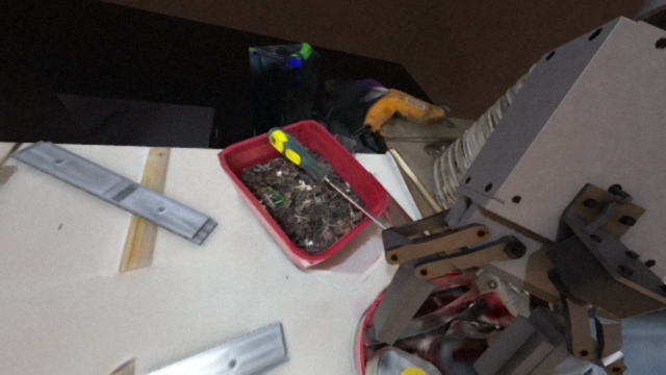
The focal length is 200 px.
I need to know: is the loose silver bar at (185, 223) over 20 cm from the camera?
=> Yes.
How far back from pixel (273, 166) is the orange drill at (411, 111) along the optical axis?
=> 21.0 cm.
Report the depth value at pixel (155, 113).
=> 69.2 cm.
quick check: pixel (616, 266) or pixel (394, 301) closer to cam?
=> Pixel (616, 266).
Need depth of pixel (35, 128) from the camera.
=> 36.0 cm.
From this vantage point, how far off is pixel (289, 123)?
=> 77.5 cm.
What's the distance to pixel (472, 293) from the camera position?
=> 23.2 cm.
